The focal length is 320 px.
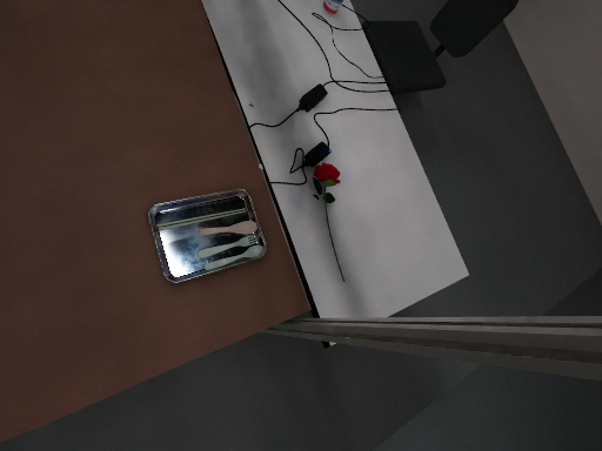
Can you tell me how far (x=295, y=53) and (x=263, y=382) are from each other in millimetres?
1361

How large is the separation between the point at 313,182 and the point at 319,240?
0.594ft

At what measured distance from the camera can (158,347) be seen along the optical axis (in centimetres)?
69.8

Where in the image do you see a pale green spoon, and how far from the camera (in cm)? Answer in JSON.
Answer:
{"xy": [213, 264], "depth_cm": 78.4}

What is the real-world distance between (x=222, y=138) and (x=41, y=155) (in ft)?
1.366

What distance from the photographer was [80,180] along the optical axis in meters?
0.729

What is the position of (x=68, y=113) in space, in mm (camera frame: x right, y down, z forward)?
(-558, -270, 758)

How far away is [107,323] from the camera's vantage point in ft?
2.214

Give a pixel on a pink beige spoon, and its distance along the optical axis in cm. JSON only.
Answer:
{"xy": [252, 228], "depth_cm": 84.0}

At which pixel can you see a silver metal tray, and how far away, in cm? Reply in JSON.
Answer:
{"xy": [172, 250], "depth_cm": 76.0}

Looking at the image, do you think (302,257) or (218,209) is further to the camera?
(302,257)

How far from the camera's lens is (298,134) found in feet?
3.261

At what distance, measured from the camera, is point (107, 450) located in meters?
1.171

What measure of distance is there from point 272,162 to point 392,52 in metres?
1.283

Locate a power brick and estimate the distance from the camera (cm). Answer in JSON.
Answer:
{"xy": [312, 156], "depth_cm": 95.5}

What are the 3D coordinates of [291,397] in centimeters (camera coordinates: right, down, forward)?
(-4.6, 79.9, 146.2)

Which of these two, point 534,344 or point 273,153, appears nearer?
point 534,344

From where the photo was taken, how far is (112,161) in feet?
2.511

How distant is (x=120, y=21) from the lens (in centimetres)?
87.0

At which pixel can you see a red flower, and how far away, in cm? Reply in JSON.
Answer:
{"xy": [328, 175], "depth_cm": 94.2}

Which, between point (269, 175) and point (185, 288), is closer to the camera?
point (185, 288)

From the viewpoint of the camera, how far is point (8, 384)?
592 mm
